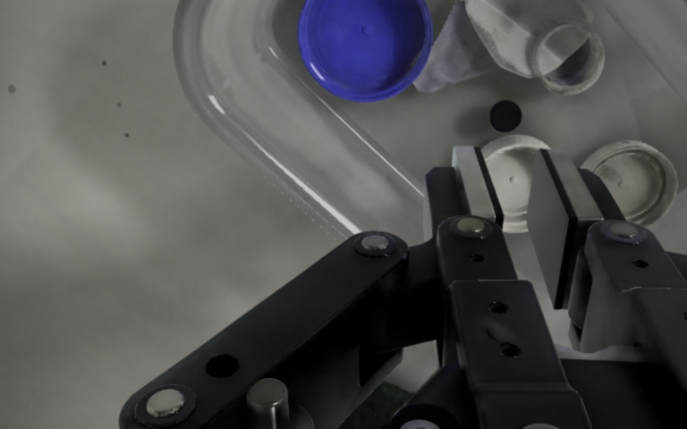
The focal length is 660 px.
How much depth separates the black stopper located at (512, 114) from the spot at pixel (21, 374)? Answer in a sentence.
The range offset of the spot at pixel (21, 374) beyond the black stopper located at (512, 114) is 7.2cm.
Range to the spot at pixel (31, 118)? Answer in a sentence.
As far as I can tell, the spot at pixel (31, 118) is 23.0cm from the camera.
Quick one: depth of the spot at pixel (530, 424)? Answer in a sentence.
As far as I can tell, the spot at pixel (530, 424) is 7.2cm from the camera.
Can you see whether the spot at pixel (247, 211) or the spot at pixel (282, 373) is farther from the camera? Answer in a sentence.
From the camera's viewpoint, the farther of the spot at pixel (247, 211) and the spot at pixel (282, 373) is the spot at pixel (247, 211).
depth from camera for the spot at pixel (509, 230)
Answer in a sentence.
The spot at pixel (509, 230) appears at a camera distance of 22.4cm.
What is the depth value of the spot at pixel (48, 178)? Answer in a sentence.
The z-distance from the camera to the spot at pixel (48, 178) is 24.0cm.
